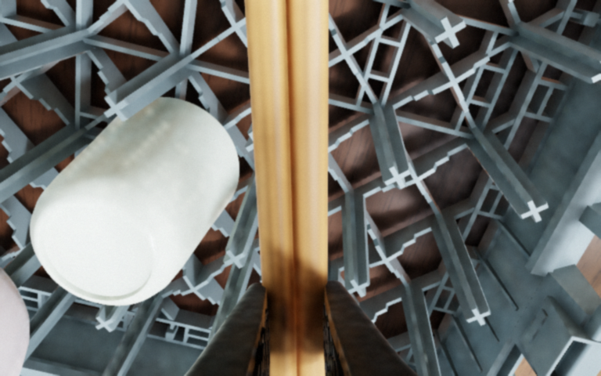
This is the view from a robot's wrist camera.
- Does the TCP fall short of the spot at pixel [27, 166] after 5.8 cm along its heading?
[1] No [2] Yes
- 2
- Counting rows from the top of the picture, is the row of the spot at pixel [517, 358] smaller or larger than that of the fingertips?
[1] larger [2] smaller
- 1
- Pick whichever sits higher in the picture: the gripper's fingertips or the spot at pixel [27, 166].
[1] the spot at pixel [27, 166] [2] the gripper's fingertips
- 1
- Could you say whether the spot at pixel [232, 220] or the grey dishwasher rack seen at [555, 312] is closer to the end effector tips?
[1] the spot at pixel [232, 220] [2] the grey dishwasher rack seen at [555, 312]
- 2
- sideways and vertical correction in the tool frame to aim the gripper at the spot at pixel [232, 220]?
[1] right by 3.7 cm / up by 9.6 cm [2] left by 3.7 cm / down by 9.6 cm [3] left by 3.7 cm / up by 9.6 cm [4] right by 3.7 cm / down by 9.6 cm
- 2
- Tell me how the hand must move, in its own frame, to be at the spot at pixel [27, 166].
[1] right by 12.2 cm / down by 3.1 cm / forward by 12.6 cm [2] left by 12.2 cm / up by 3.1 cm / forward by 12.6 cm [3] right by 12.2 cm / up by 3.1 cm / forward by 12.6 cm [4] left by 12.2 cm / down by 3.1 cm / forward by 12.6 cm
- 4
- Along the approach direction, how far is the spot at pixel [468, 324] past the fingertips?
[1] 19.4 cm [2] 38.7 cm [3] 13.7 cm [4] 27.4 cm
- 3
